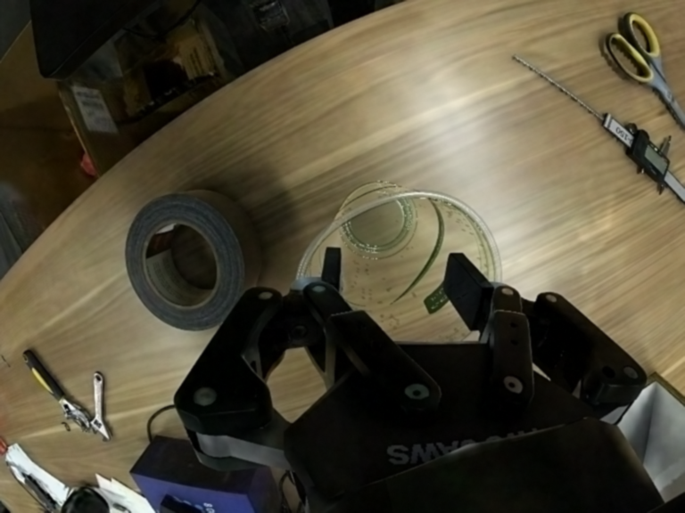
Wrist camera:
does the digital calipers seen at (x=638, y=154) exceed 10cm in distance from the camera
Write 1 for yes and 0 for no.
1
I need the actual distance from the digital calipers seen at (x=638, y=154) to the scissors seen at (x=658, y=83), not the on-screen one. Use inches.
I get 3.9in.
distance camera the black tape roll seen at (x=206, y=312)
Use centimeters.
It's about 29.2cm away.
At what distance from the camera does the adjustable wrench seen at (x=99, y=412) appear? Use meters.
Its depth is about 0.400m.
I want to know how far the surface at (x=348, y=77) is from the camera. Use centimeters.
Looks like 28.2cm.
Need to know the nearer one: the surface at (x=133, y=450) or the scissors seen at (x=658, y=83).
That's the scissors seen at (x=658, y=83).
